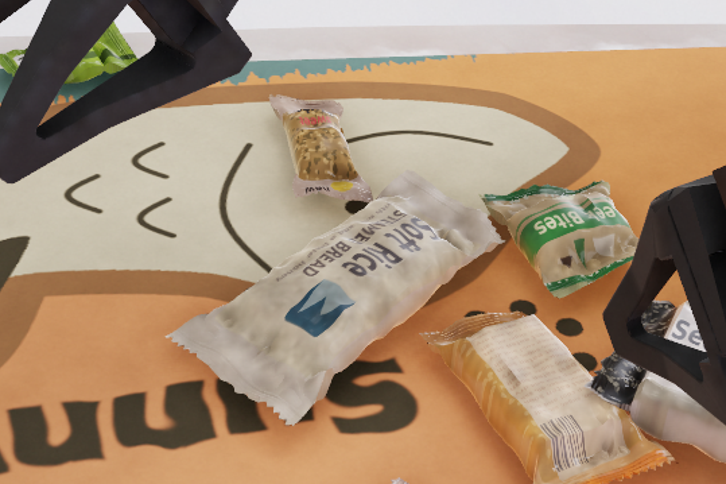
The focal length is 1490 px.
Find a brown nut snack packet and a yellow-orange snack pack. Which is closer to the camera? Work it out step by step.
Brown nut snack packet: at (305, 134), depth ≈ 61.6 cm
Yellow-orange snack pack: at (540, 419), depth ≈ 49.4 cm
Compare the depths: 49.4 < 61.6
Closer to the camera: yellow-orange snack pack
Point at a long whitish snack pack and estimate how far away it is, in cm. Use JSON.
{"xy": [274, 322], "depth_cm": 51.9}
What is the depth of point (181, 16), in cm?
41.7
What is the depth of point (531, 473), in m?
0.497
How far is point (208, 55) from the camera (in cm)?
42.4
